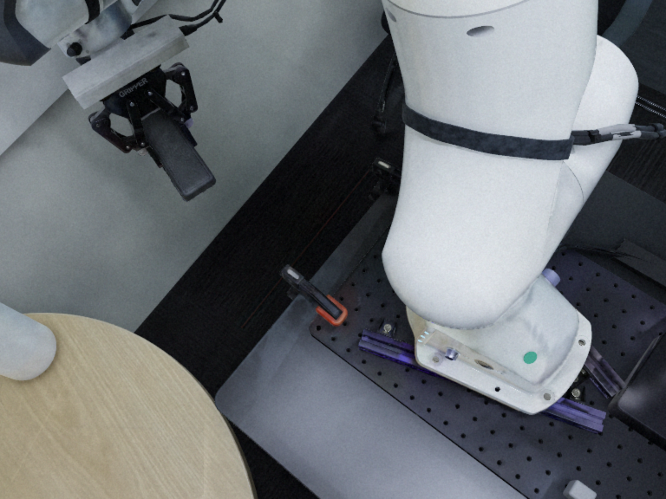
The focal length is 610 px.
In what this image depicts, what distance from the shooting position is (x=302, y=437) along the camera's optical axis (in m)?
0.777

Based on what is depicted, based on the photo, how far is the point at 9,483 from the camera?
2.864 feet

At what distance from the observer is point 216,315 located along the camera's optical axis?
1.659 meters

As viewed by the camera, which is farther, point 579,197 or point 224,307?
point 224,307

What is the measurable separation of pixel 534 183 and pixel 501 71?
8.4 centimetres

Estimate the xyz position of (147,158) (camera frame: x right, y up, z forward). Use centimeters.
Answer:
(-39.2, 19.4, 128.6)

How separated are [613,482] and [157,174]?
1051mm

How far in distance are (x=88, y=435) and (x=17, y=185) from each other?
1.465 ft

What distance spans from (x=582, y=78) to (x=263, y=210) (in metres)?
1.477

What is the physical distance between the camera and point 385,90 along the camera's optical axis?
1750mm

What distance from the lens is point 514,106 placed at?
1.063 feet

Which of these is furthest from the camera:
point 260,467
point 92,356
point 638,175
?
point 638,175

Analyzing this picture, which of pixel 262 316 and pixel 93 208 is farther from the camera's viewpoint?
pixel 262 316

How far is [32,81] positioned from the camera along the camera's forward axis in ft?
3.003

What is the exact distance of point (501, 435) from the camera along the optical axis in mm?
747

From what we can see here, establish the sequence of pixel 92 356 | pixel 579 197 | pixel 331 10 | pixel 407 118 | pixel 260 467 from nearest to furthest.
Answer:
1. pixel 407 118
2. pixel 579 197
3. pixel 92 356
4. pixel 260 467
5. pixel 331 10

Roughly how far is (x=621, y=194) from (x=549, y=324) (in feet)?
1.023

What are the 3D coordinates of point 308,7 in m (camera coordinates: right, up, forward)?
(-0.061, 0.593, 1.490)

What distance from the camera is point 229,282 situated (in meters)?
1.693

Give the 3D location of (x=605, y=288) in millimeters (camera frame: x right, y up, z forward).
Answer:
(359, -52, 805)

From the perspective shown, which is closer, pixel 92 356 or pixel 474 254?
pixel 474 254

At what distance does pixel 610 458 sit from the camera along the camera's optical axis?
0.727m

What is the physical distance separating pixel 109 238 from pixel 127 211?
71 mm
